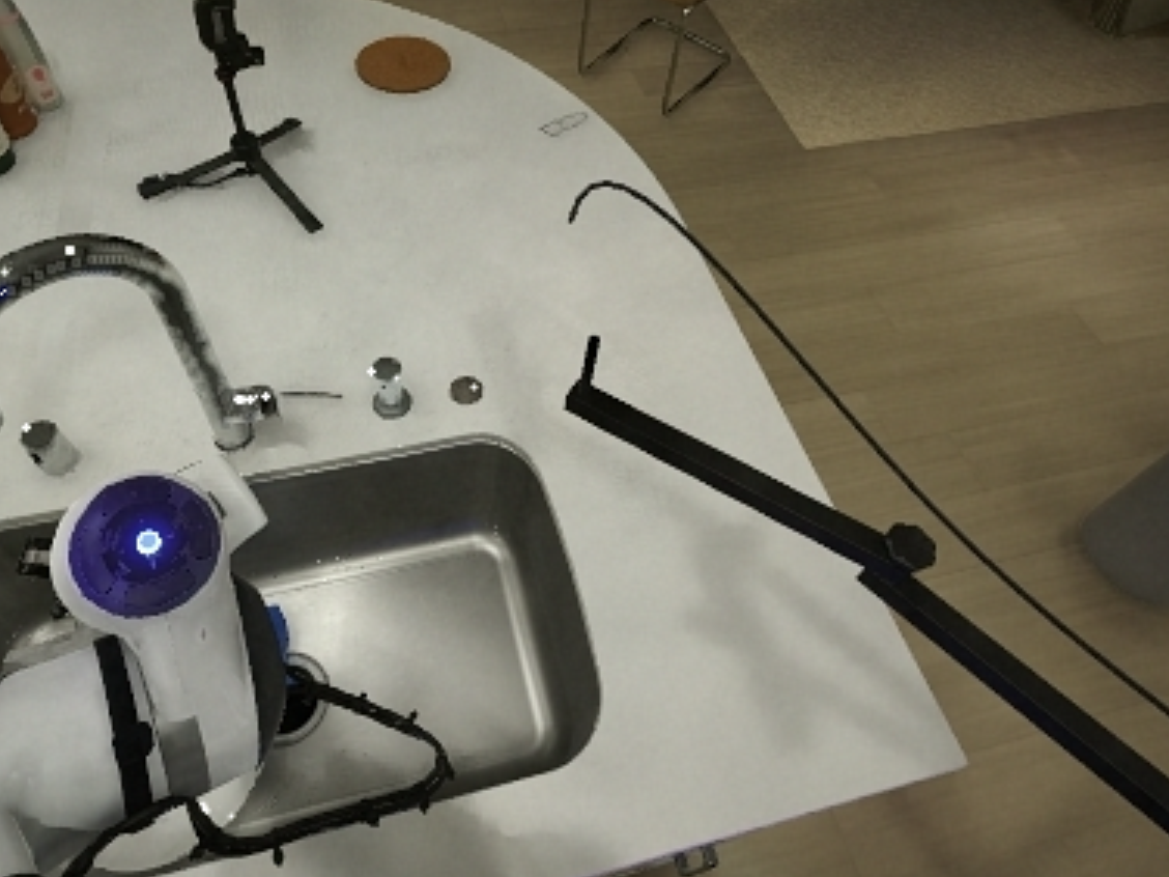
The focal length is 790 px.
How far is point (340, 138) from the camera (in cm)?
138.4
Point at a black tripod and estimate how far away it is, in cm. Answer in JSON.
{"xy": [212, 23], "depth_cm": 108.7}
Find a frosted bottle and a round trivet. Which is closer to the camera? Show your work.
Frosted bottle: pixel (29, 51), depth ≈ 130.6 cm
Round trivet: pixel (411, 73), depth ≈ 149.1 cm
Depths: 130.6 < 149.1
Closer to the camera: frosted bottle
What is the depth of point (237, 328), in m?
1.12
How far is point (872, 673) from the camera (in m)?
0.87
